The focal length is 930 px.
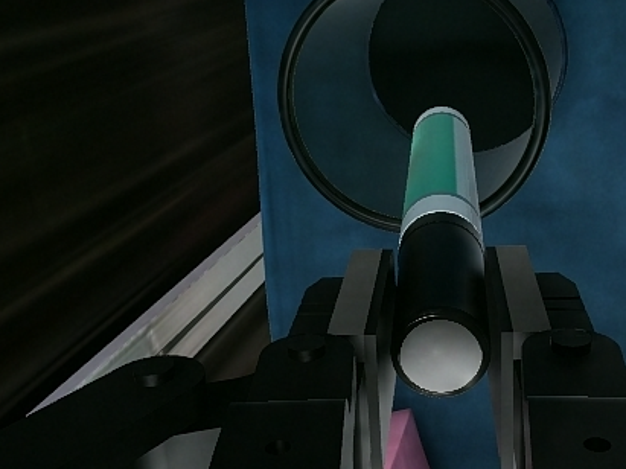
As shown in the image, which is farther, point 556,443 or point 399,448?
point 399,448

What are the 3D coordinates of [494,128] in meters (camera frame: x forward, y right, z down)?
(0.390, 0.076, -0.045)

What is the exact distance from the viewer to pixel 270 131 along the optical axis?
41.8cm

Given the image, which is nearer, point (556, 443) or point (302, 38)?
point (556, 443)

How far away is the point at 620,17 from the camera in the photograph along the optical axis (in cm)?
36.3

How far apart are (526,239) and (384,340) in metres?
0.283

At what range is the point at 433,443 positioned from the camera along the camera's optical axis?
0.458 meters

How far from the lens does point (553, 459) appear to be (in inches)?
3.22

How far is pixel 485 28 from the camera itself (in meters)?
0.377

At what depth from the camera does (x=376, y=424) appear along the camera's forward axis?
0.128 m

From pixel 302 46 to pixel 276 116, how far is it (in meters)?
0.106

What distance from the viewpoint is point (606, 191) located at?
0.388m

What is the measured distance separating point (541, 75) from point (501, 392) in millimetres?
183

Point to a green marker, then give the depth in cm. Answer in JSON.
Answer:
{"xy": [428, 174], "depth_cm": 19.9}

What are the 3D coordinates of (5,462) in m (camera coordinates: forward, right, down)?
(0.099, -0.032, 0.024)

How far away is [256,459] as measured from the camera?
0.086 meters

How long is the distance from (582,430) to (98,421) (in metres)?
0.053

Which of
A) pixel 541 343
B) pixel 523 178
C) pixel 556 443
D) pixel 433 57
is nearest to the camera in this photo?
pixel 556 443
